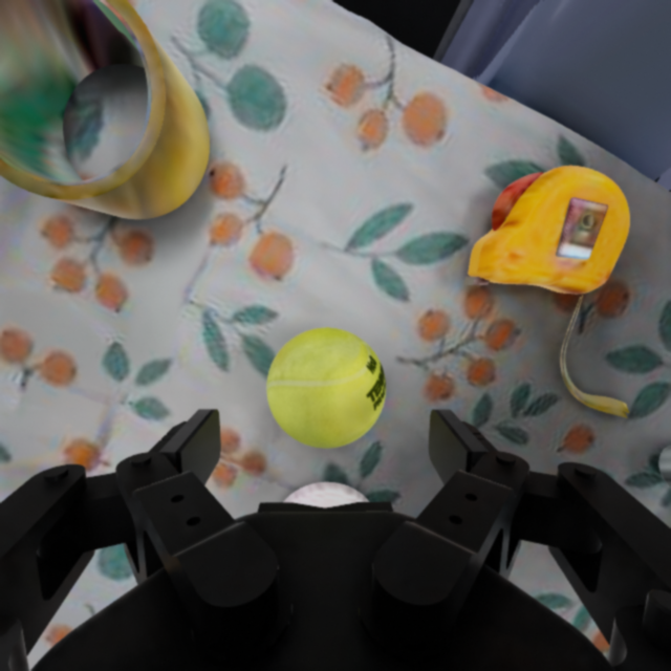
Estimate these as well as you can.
From where the picture was taken, the yellow tennis ball near (x=325, y=403) is about 6.6 in away.
The real-world distance between the yellow tape measure near (x=540, y=216) and the yellow tennis ball near (x=325, y=403) is approximately 5.9 in.
The straight-line distance between the spot at pixel (x=631, y=569) and the spot at pixel (x=332, y=434) is 4.8 in.
Subtracting the depth of the spot at pixel (x=117, y=542) from that of the yellow tape measure near (x=540, y=216) gives 3.8 in.
